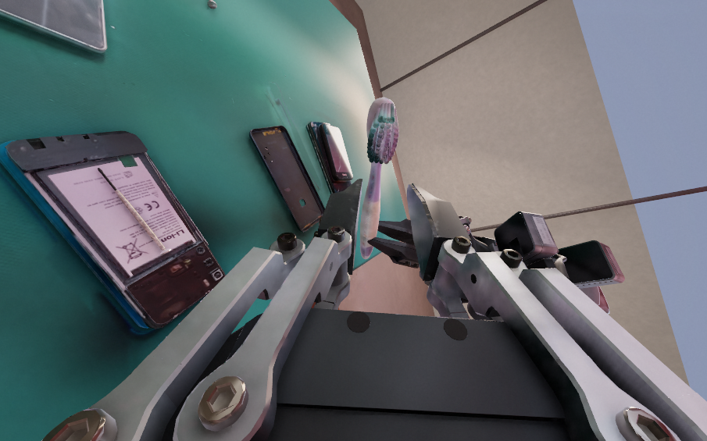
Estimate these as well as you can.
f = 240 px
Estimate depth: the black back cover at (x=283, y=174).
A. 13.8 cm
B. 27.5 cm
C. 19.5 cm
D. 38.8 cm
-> D
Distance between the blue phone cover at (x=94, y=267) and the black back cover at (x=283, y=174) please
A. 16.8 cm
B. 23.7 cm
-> B
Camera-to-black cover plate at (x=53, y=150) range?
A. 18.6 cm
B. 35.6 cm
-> A
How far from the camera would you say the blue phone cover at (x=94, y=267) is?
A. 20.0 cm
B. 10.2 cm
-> A
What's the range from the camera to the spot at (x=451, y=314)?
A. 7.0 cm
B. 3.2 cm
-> A
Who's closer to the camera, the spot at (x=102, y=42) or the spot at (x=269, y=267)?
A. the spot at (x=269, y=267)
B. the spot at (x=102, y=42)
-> A
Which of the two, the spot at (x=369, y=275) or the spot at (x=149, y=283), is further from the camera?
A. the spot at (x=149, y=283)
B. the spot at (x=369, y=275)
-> B
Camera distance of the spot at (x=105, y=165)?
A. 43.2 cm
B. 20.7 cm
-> B
